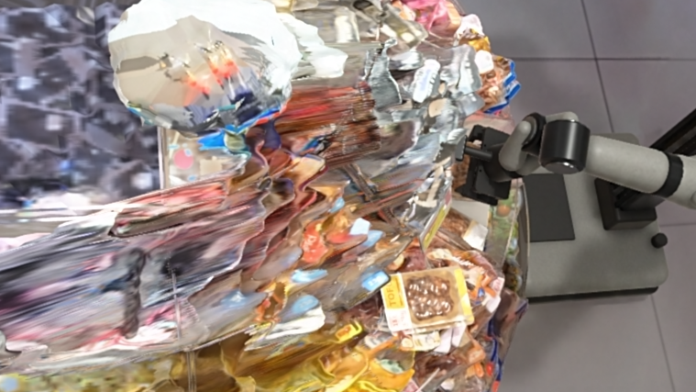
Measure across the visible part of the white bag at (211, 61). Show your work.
Actual size ≈ 17.0 cm
Opposite edges: (108, 43), (294, 76)
Size in the image = √((294 − 108)² + (76 − 43)²) = 189 px
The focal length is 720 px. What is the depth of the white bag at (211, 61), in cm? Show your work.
Distance = focal length × actual size / size in the image = 720 × 17.0 / 189 = 64.8 cm
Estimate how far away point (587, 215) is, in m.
2.025
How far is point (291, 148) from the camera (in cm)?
77.0
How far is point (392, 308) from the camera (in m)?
0.955
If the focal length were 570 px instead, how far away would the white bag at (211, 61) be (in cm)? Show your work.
Distance = focal length × actual size / size in the image = 570 × 17.0 / 189 = 51.3 cm
